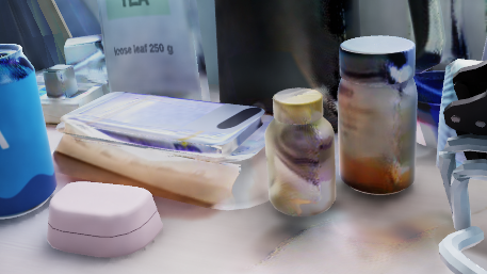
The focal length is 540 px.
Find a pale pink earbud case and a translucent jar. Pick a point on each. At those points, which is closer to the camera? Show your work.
Pale pink earbud case: at (117, 220), depth ≈ 34.9 cm
Translucent jar: at (370, 170), depth ≈ 38.7 cm
Depths: 34.9 < 38.7
Answer: pale pink earbud case
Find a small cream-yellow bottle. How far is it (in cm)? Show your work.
Position in the image: (294, 122)
Opposite edges: (297, 87), (302, 216)
Size in the image = √((302 - 297)² + (216 - 87)²) = 129 px
Physical size ≈ 8.8 cm
Depth = focal length · physical size / size in the image = 540 · 8.8 / 129 = 36.8 cm
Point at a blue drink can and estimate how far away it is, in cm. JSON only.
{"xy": [23, 165], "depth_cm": 39.8}
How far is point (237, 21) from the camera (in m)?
0.487
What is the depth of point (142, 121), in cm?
46.4
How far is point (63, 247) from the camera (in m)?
0.361
